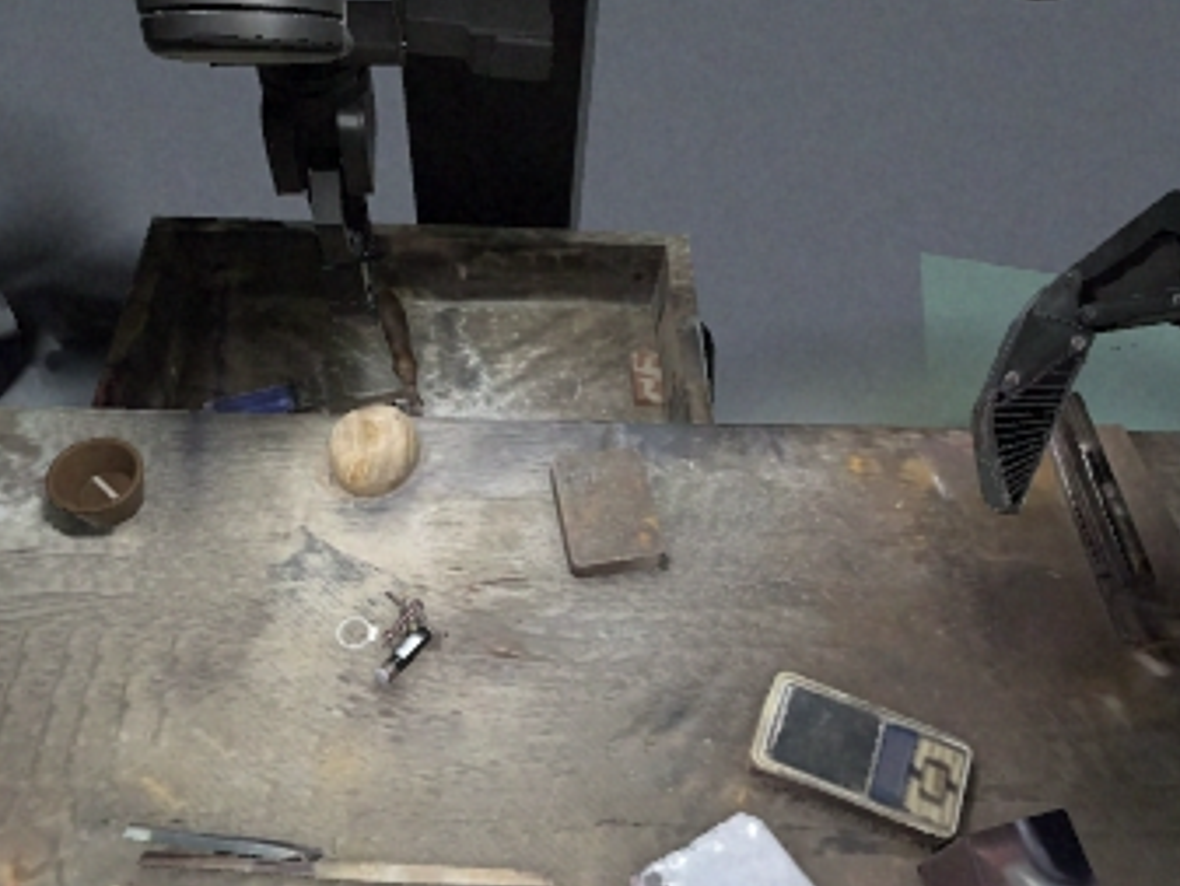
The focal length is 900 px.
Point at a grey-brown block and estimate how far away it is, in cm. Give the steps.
Pixel: (600, 488)
Edges: (560, 521), (654, 503)
Apparent span = √((654 - 560)² + (521 - 503)²) = 96 px
Physical span ≈ 6.3 cm
Distance = focal length · physical span / apparent span = 900 · 6.3 / 96 = 59.1 cm
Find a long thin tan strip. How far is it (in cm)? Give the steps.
Pixel: (512, 877)
Edges: (140, 859), (552, 882)
Apparent span = √((552 - 140)² + (882 - 859)²) = 413 px
Physical span ≈ 21.8 cm
Distance = focal length · physical span / apparent span = 900 · 21.8 / 413 = 47.5 cm
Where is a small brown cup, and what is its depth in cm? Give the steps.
Pixel: (124, 474)
Edges: (45, 481), (142, 481)
Apparent span = 142 - 45 = 97 px
Physical span ≈ 6.0 cm
Distance = focal length · physical span / apparent span = 900 · 6.0 / 97 = 55.7 cm
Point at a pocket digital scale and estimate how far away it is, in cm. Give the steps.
Pixel: (887, 793)
Edges: (757, 718), (962, 796)
Apparent span = √((962 - 757)² + (796 - 718)²) = 219 px
Physical span ≈ 11.9 cm
Distance = focal length · physical span / apparent span = 900 · 11.9 / 219 = 48.9 cm
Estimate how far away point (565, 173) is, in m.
0.795
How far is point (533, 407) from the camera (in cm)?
79.0
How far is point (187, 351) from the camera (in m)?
0.801
